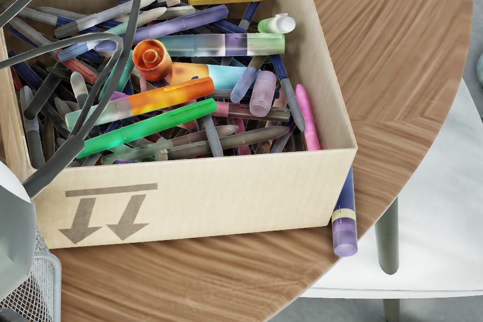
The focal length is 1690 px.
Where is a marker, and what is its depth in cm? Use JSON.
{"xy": [184, 49], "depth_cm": 127.8}
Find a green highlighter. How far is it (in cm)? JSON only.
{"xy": [125, 135], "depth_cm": 120.9}
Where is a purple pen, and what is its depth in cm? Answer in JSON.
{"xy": [189, 23], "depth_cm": 128.3}
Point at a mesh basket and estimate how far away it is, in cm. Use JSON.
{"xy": [45, 264], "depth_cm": 116.1}
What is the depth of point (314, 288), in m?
1.715
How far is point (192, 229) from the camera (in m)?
1.241
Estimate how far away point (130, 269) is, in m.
1.232
